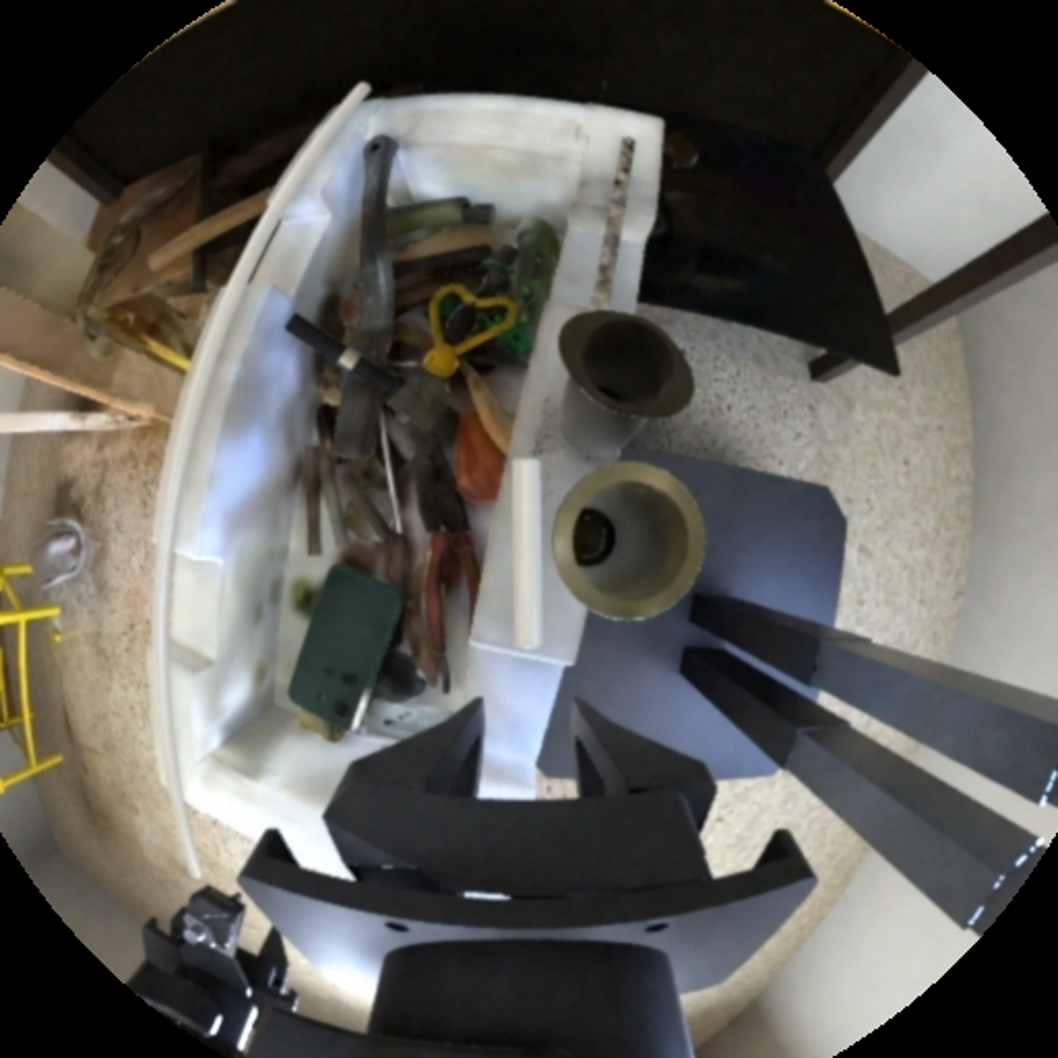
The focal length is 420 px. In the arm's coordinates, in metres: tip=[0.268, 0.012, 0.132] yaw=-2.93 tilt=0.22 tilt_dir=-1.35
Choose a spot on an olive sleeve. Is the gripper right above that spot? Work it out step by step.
Olive sleeve: at (668, 517)
Going straight down, the gripper lands at: (529, 648)
Gap right in the picture ≈ 0.052 m
Gap up in the picture ≈ 0.073 m
Picture right, in the arm's axes = (cos(yaw), sin(yaw)) = (cos(-2.93), sin(-2.93)) = (-0.978, -0.210)
Picture up, in the arm's axes = (-sin(yaw), cos(yaw)) = (0.210, -0.978)
Move = gap right · picture right + gap up · picture up = 0.052 · (-0.978, -0.210) + 0.073 · (0.210, -0.978) = (-0.036, -0.082) m
New position = tip + move = (0.268, 0.012) + (-0.036, -0.082) = (0.232, -0.070) m
Length of the move = √((-0.036)² + (-0.082)²) = 0.090 m
Lined up (within 0.02 m)? 0.090 ≥ 0.02, so no
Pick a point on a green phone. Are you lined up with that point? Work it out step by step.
Green phone: at (333, 664)
Going straight down, the gripper lands at: (529, 648)
Gap right in the picture ≈ -0.190 m
Gap up in the picture ≈ -0.059 m
Picture right, in the arm's axes = (cos(yaw), sin(yaw)) = (cos(-2.93), sin(-2.93)) = (-0.978, -0.210)
Picture up, in the arm's axes = (-sin(yaw), cos(yaw)) = (0.210, -0.978)
Move = gap right · picture right + gap up · picture up = -0.190 · (-0.978, -0.210) + (-0.059) · (0.210, -0.978) = (0.173, 0.098) m
New position = tip + move = (0.268, 0.012) + (0.173, 0.098) = (0.441, 0.110) m
Length of the move = √(0.173² + 0.098²) = 0.199 m
Lined up (within 0.02 m)? 0.199 ≥ 0.02, so no
